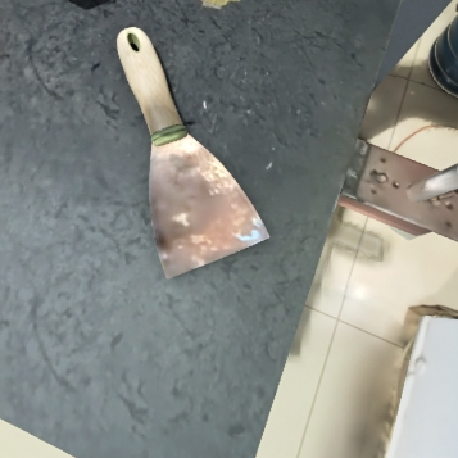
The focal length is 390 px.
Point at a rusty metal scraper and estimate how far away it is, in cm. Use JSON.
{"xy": [189, 184], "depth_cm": 27.7}
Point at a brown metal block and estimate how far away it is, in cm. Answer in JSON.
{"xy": [418, 200], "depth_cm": 29.1}
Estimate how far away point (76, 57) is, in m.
0.320
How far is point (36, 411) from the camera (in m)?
0.241
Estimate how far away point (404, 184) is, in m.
0.299
